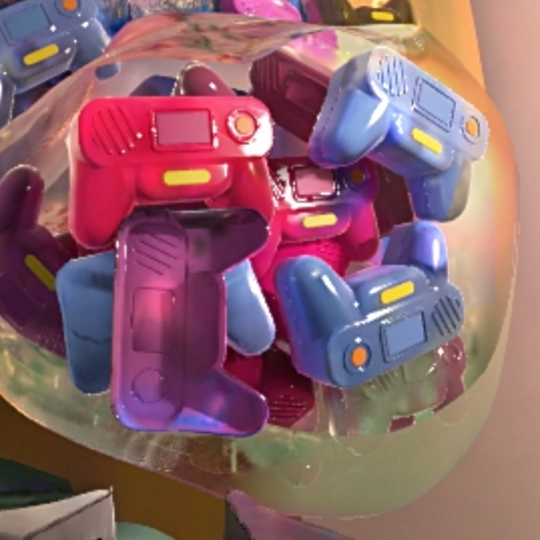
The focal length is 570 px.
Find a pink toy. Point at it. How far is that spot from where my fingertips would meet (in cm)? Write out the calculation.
Where the fingertips would meet: pixel (169, 510), depth ≈ 14.2 cm
Pink toy: pixel (129, 149), depth ≈ 28.4 cm
Ahead = object depth − fingertip depth = 28.4 − 14.2 = 14.2 cm
Right of the fingertips ≈ -2.7 cm
Down from the fingertips ≈ -10.9 cm
Total distance = √(ahead² + right² + down²) = √(14.2² + (-2.7)² + (-10.9)²) = 18.1 cm
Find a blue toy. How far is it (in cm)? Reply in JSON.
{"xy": [376, 324], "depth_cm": 30.1}
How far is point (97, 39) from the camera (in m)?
0.396
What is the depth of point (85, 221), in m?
0.281
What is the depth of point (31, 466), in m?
0.829
